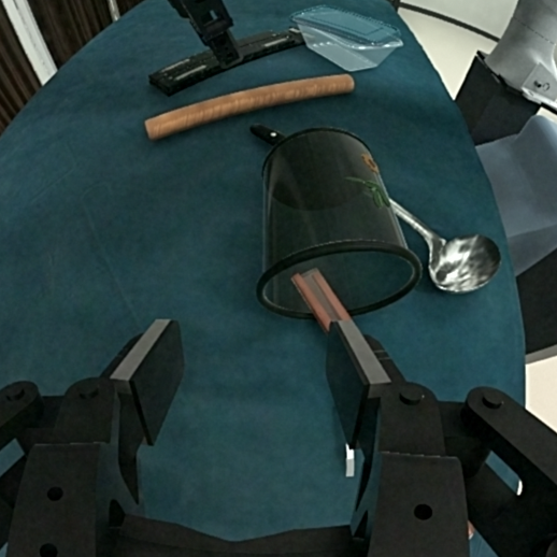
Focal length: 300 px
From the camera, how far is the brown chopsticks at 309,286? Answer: 204 millimeters.
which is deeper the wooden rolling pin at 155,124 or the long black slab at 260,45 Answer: The long black slab.
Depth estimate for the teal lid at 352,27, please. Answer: 303 millimeters.
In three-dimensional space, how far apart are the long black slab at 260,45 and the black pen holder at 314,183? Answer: 357 millimeters.
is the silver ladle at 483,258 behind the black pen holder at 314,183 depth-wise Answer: Yep.
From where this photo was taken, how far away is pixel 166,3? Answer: 520 millimeters.
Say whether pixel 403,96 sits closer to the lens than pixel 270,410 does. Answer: Nope.
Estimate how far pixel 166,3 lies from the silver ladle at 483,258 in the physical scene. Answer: 898 millimeters.
